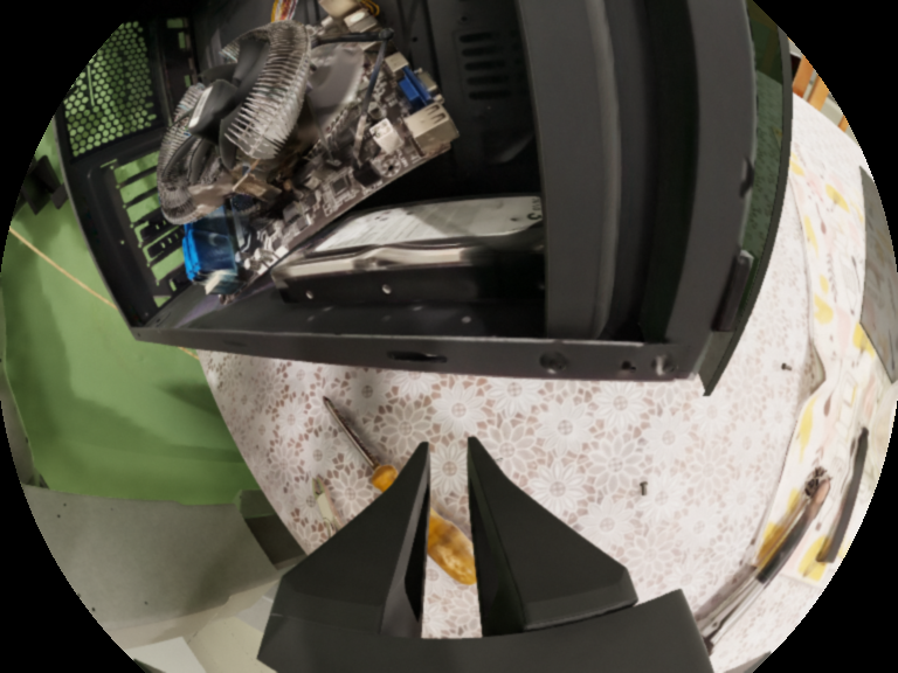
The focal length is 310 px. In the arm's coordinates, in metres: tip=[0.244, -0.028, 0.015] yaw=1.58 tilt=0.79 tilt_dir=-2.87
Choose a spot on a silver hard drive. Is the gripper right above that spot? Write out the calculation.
Silver hard drive: at (425, 252)
Spot straight below the gripper: (482, 447)
Offset right in the image ≈ -0.002 m
Offset up in the image ≈ 0.072 m
Image right, in the arm's axes = (cos(yaw), sin(yaw)) = (cos(1.58), sin(1.58)) = (-0.009, 1.000)
Image up, in the arm's axes = (-sin(yaw), cos(yaw)) = (-1.000, -0.009)
Move = offset right * image right + offset up * image up = -0.002 * (-0.009, 1.000) + 0.072 * (-1.000, -0.009) = (-0.072, -0.003) m
Target = tip + move = (0.244, -0.028) + (-0.072, -0.003) = (0.172, -0.031) m
Length of the move = sqrt((-0.072)^2 + (-0.003)^2) = 0.072 m
Lined up (within 0.02 m)? 0.072 >= 0.02, so no
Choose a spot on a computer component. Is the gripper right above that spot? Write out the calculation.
Computer component: at (305, 127)
Spot straight below the gripper: (482, 447)
Offset right in the image ≈ -0.071 m
Offset up in the image ≈ 0.167 m
Image right, in the arm's axes = (cos(yaw), sin(yaw)) = (cos(1.58), sin(1.58)) = (-0.009, 1.000)
Image up, in the arm's axes = (-sin(yaw), cos(yaw)) = (-1.000, -0.009)
Move = offset right * image right + offset up * image up = -0.071 * (-0.009, 1.000) + 0.167 * (-1.000, -0.009) = (-0.166, -0.073) m
Target = tip + move = (0.244, -0.028) + (-0.166, -0.073) = (0.078, -0.101) m
Length of the move = sqrt((-0.166)^2 + (-0.073)^2) = 0.181 m
Lined up (within 0.02 m)? 0.181 >= 0.02, so no
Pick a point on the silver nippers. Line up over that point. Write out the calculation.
Silver nippers: at (325, 498)
Spot straight below the gripper: (482, 447)
Offset right in the image ≈ -0.113 m
Offset up in the image ≈ -0.041 m
Image right, in the arm's axes = (cos(yaw), sin(yaw)) = (cos(1.58), sin(1.58)) = (-0.009, 1.000)
Image up, in the arm's axes = (-sin(yaw), cos(yaw)) = (-1.000, -0.009)
Move = offset right * image right + offset up * image up = -0.113 * (-0.009, 1.000) + (-0.041) * (-1.000, -0.009) = (0.042, -0.113) m
Target = tip + move = (0.244, -0.028) + (0.042, -0.113) = (0.286, -0.141) m
Length of the move = sqrt(0.042^2 + (-0.113)^2) = 0.121 m
Lined up before moving (within 0.02 m)? 0.121 >= 0.02, so no
